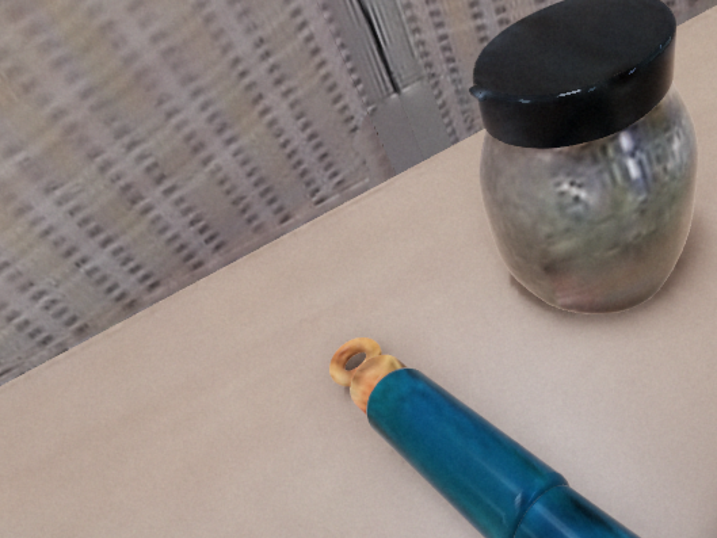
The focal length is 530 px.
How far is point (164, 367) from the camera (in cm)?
30.7
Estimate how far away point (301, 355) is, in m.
0.27
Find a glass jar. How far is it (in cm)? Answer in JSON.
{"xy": [607, 198], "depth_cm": 18.2}
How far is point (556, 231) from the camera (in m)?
0.19
